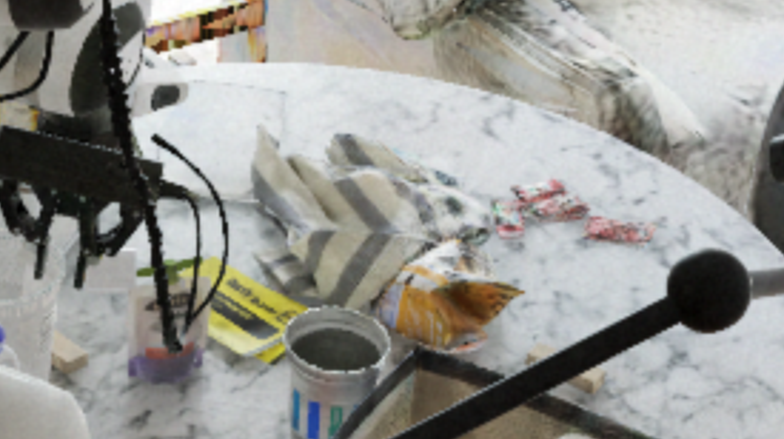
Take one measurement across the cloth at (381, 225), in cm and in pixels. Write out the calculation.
Actual span ≈ 24.7 cm
Endpoints: (257, 210), (489, 239)
Apparent span = sqrt((489 - 257)^2 + (239 - 210)^2) = 234 px
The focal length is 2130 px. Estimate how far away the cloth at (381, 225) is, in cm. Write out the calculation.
Depth = focal length * actual span / apparent span = 2130 * 24.7 / 234 = 224.8 cm
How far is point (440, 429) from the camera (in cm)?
105.8
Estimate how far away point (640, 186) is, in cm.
238.0
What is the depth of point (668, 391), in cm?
208.0
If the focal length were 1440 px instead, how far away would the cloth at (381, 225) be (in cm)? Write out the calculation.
Depth = focal length * actual span / apparent span = 1440 * 24.7 / 234 = 152.0 cm
